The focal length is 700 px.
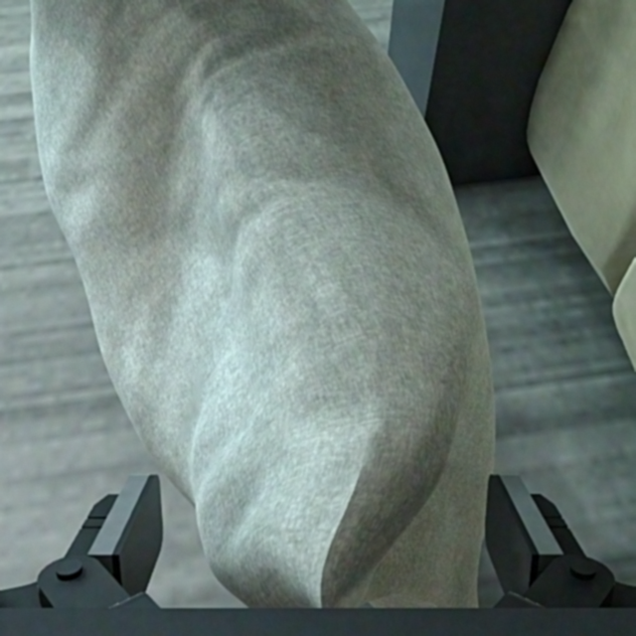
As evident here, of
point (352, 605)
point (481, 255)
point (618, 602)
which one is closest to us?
point (618, 602)

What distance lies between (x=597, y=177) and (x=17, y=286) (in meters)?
0.504

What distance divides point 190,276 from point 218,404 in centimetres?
6.9

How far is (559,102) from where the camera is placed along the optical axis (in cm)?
56.3

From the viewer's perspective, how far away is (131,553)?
0.504 ft

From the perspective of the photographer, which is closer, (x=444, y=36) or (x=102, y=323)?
(x=102, y=323)

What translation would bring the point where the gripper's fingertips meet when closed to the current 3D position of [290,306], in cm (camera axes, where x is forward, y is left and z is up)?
(0.6, 0.9, 5.1)

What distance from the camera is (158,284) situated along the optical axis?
28.2 cm

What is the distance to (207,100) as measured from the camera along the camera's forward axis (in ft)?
0.862

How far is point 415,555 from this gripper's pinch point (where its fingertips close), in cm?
15.6

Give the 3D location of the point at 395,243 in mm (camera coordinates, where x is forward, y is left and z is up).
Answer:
(208, -23, 22)

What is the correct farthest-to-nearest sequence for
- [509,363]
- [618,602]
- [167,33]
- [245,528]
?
[509,363] → [167,33] → [245,528] → [618,602]

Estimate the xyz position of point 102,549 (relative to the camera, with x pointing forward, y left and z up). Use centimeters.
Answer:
(14.6, 4.5, -4.8)

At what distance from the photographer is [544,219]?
676 millimetres

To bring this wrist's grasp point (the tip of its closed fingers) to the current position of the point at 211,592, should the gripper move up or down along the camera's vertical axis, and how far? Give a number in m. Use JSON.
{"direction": "down", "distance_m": 0.150}

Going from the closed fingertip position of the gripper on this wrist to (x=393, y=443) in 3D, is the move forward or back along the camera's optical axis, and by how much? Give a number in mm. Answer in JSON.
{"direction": "back", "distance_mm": 30}

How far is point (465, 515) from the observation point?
38.0 cm

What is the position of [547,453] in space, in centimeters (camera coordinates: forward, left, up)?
(55.3, -18.2, -10.8)

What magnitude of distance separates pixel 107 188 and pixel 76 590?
20.7 cm

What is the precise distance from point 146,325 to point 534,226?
489 millimetres

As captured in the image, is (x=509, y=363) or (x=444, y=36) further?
(x=509, y=363)

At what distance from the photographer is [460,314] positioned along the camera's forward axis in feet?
0.685

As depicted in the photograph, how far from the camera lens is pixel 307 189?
22.1cm

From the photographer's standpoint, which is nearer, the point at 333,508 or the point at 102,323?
the point at 333,508

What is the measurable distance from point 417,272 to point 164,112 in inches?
5.71

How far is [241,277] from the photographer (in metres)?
0.223
